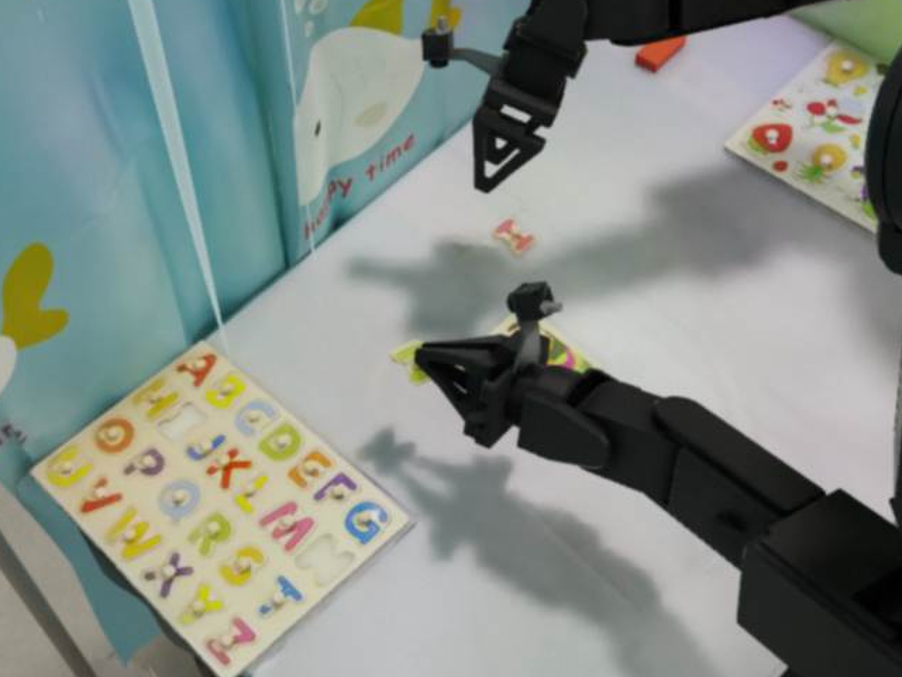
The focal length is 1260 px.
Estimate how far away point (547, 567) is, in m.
1.119
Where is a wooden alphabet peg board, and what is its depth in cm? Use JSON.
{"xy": [333, 560], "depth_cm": 113.4}
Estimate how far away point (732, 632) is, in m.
1.073
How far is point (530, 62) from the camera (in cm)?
110.8
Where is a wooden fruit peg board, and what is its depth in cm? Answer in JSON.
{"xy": [832, 195], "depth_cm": 132.0}
